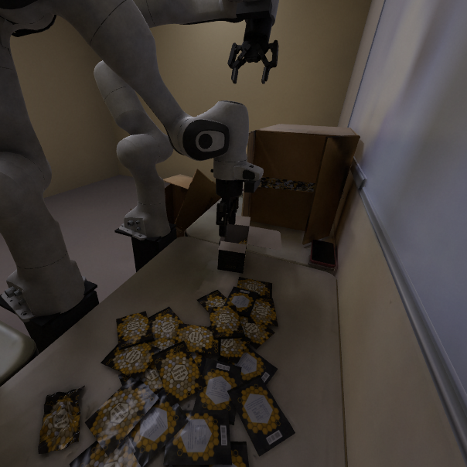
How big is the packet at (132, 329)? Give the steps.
Real size ≈ 7.5 cm
Opposite edges: (117, 334), (149, 325)
Apparent size = √((149 − 117)² + (334 − 325)²) = 33 px
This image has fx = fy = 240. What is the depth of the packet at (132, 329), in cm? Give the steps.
Depth = focal length × real size / apparent size = 240 × 7.5 / 33 = 54.5 cm
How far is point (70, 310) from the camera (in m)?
0.626
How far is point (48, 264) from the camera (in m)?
0.557
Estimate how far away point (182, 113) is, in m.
0.608
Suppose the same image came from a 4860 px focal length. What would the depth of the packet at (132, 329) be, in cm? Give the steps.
Depth = focal length × real size / apparent size = 4860 × 7.5 / 33 = 1104.5 cm
